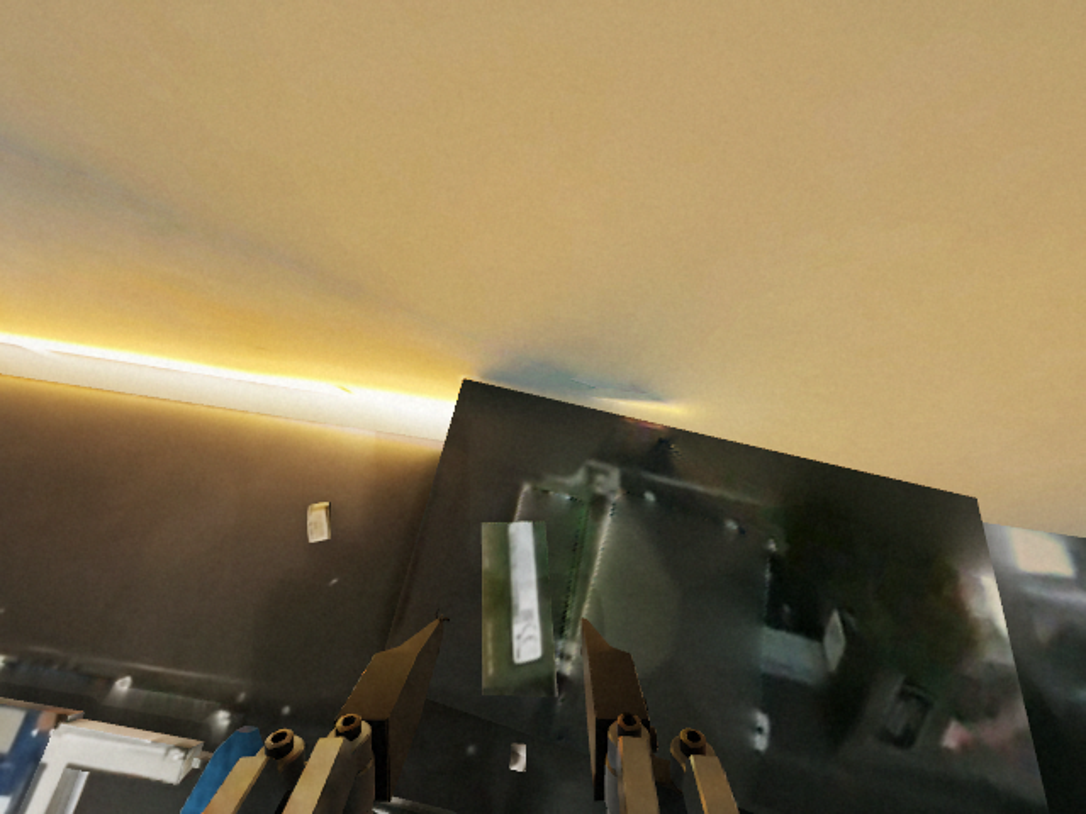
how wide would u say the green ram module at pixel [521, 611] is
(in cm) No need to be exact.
Looks like 3 centimetres.
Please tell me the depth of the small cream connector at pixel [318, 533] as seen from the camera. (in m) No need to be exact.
0.23 metres, roughly.
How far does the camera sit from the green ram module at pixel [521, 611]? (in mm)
That's 182 millimetres.
